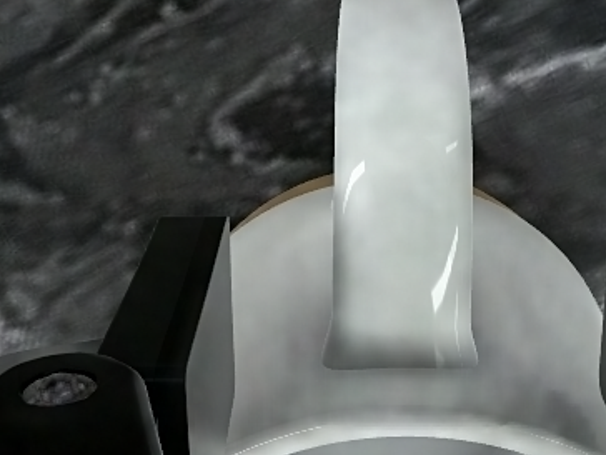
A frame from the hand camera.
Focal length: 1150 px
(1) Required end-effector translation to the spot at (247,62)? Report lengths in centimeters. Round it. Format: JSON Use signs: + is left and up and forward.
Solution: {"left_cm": 3, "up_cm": 0, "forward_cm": 11}
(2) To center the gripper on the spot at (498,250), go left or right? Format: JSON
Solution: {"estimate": "right"}
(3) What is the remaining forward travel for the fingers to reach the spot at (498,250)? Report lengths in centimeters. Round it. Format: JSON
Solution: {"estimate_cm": 5}
